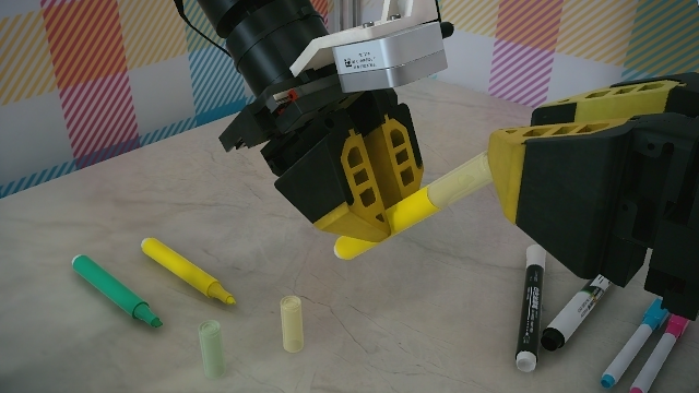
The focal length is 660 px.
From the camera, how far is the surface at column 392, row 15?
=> 321 mm from the camera.
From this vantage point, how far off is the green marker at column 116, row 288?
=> Approximately 523 mm.
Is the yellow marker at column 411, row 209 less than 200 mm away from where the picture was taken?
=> No
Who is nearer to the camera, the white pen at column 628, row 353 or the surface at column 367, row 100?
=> Should be the surface at column 367, row 100.
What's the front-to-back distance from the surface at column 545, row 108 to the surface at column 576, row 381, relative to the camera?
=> Depth difference is 152 mm.
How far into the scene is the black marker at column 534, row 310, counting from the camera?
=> About 497 mm from the camera.
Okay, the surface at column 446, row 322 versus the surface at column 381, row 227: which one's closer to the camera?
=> I'd say the surface at column 381, row 227.
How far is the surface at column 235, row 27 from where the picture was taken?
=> I'd estimate 366 mm.
